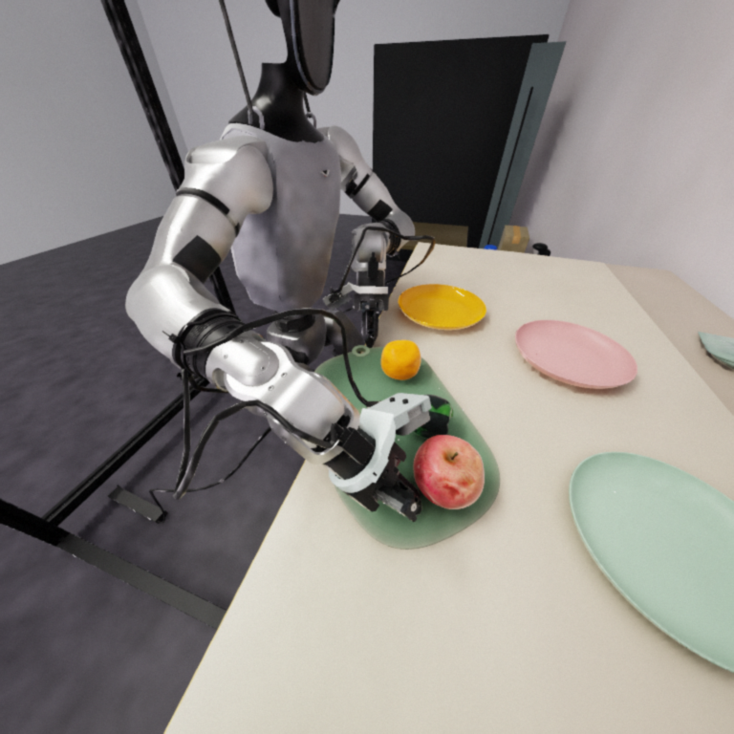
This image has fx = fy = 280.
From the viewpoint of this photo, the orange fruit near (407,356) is forty-two centimetres away.
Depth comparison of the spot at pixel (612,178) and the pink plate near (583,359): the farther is the spot at pixel (612,178).
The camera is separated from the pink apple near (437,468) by twenty-seven centimetres.
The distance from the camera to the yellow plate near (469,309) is sixty-four centimetres.
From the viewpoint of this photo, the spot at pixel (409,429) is twenty-seven centimetres away.
